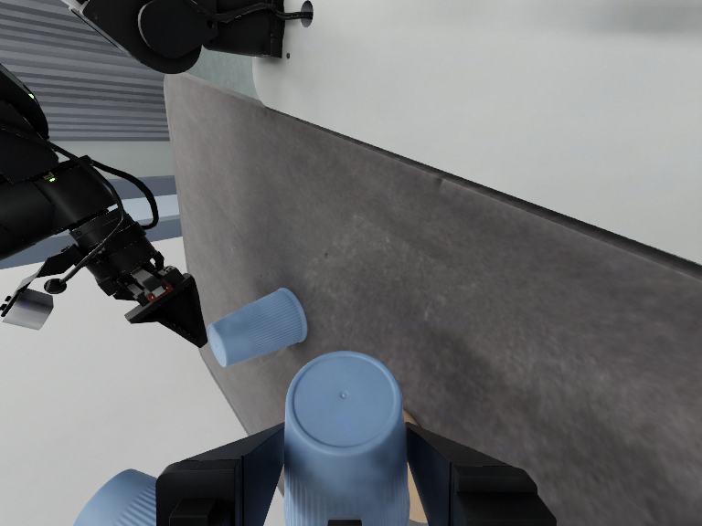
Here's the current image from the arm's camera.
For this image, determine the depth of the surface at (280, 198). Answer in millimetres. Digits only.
387
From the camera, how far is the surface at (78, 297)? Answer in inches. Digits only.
42.7
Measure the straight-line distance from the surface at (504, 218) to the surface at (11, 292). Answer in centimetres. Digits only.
152.3
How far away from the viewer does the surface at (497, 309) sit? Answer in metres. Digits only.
0.215
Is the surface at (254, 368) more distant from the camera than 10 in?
Yes
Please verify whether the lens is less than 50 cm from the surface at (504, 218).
Yes
